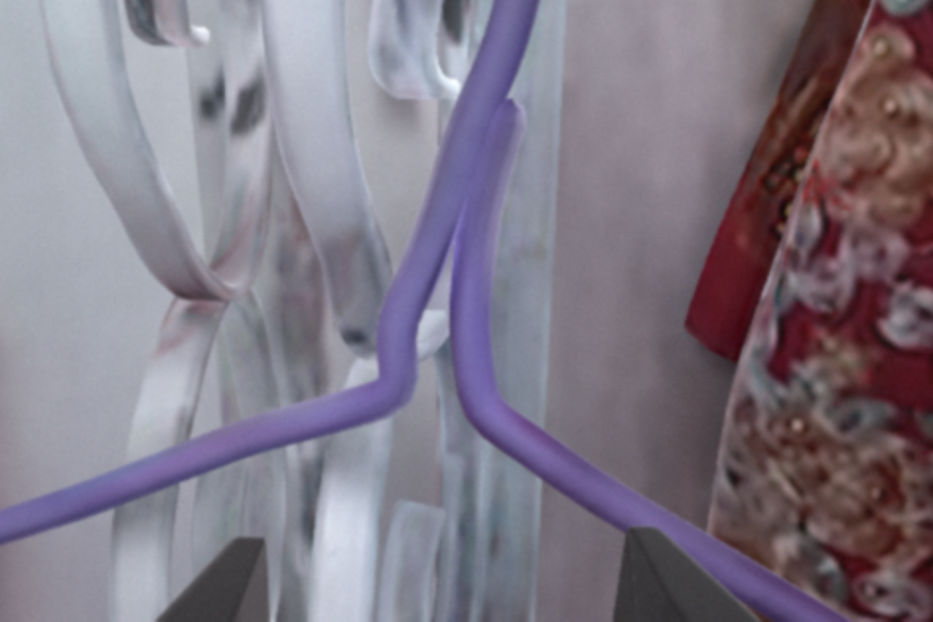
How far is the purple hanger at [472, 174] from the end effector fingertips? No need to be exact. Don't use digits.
five centimetres
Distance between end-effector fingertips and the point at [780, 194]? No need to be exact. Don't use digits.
thirty-three centimetres
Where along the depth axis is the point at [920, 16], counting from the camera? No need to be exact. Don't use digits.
thirty centimetres
